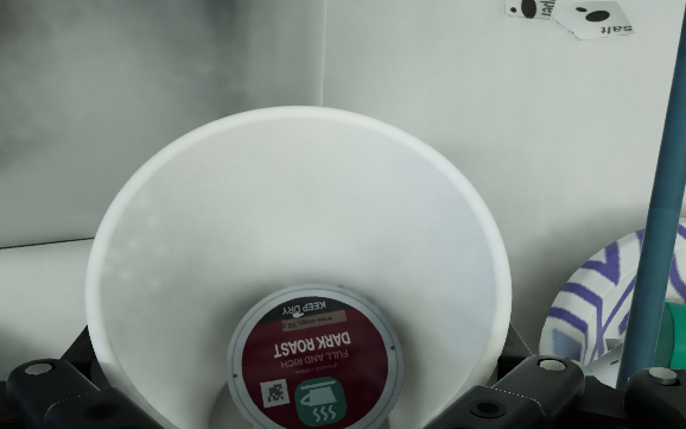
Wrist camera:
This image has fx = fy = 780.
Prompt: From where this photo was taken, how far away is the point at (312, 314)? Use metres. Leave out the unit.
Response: 0.225

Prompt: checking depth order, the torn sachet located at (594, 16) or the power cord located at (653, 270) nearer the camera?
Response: power cord

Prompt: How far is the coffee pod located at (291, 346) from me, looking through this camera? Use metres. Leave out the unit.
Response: 0.219

